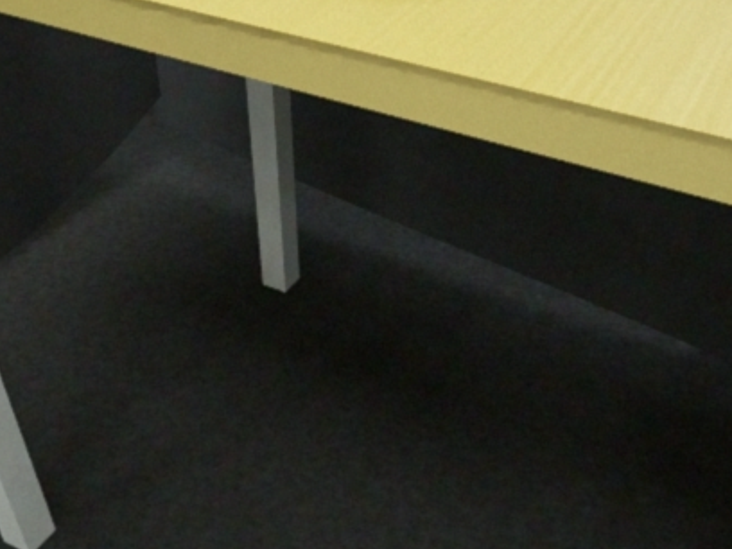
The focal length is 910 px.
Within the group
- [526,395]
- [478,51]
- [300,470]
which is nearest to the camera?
[478,51]

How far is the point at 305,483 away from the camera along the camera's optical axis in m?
1.09

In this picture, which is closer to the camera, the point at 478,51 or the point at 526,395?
the point at 478,51

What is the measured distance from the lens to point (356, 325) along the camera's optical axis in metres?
1.32

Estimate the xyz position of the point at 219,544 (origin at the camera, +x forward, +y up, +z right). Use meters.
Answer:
(1.018, -0.308, -0.167)

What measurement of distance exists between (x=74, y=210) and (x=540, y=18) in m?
1.31

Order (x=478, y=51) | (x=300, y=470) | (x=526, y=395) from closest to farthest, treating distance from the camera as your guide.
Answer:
(x=478, y=51)
(x=300, y=470)
(x=526, y=395)

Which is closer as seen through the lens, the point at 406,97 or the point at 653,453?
the point at 406,97

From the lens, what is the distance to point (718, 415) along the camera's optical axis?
1.19m

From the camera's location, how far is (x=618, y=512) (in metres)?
1.06

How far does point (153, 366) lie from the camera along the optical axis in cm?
124.6

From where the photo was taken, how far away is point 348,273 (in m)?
1.42

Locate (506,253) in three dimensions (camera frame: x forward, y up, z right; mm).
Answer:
(1358, 30, 210)

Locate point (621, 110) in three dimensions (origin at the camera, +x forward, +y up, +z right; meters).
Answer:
(0.300, 0.053, 0.083)

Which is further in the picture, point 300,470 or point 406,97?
point 300,470

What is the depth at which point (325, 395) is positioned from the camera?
120.6cm

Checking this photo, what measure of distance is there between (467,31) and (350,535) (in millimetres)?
789

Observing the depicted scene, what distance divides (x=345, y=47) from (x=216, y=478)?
841 millimetres

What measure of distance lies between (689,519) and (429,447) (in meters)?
0.32

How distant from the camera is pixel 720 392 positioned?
1219mm

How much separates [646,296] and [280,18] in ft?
3.34

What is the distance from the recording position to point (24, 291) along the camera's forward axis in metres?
1.37

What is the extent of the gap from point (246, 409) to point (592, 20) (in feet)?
2.97
